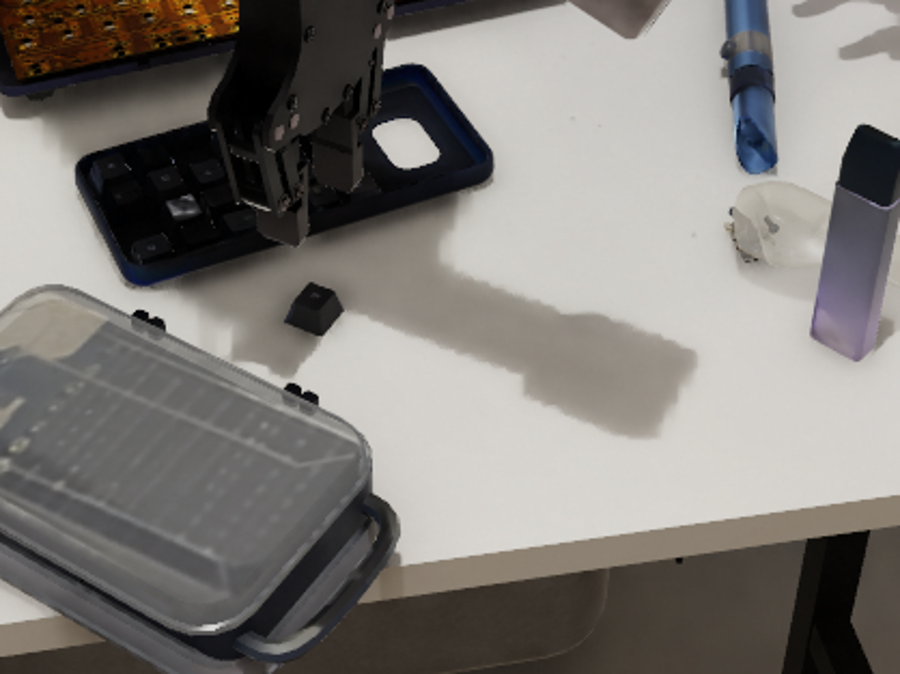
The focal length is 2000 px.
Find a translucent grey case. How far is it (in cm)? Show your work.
Pixel: (255, 496)
Edge pixels: (62, 615), (214, 355)
Span in the image = √((214 - 62)² + (615 - 355)²) = 301 px
True span ≈ 10.5 cm
Distance from the camera = focal length · true span / span in the image = 2000 · 10.5 / 301 = 69.8 cm
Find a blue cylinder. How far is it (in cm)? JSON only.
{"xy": [748, 106], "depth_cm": 87.5}
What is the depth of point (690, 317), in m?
0.80
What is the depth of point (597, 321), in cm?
80.0
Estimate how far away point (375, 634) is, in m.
1.43
